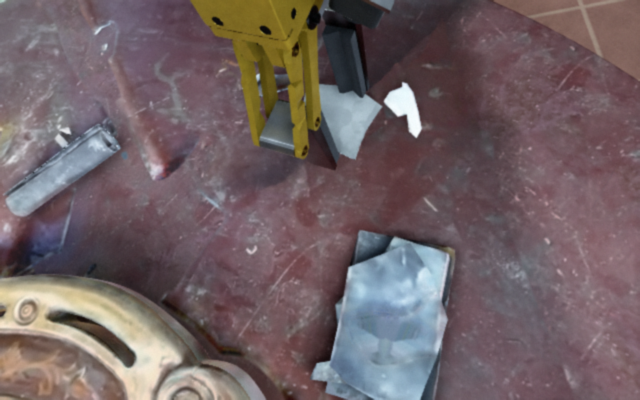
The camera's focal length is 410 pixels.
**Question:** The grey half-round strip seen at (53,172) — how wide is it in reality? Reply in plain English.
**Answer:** Best guess: 30 millimetres.

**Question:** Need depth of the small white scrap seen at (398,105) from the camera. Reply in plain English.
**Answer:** The depth is 347 millimetres.

